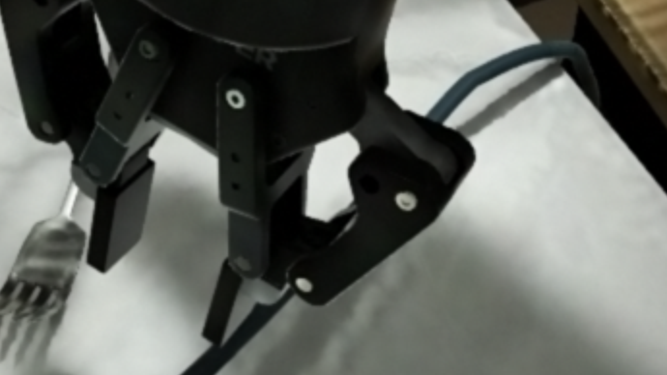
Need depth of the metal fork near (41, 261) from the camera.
Around 43.2cm.
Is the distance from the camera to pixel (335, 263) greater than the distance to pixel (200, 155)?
Nope.
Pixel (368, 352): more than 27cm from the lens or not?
Yep.
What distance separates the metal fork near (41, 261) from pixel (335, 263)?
Around 20.0cm.
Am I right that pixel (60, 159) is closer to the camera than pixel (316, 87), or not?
Nope.
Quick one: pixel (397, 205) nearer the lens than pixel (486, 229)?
Yep.
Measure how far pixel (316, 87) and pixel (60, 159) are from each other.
Around 24.7cm.
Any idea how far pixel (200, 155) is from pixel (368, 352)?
Around 12.0cm.
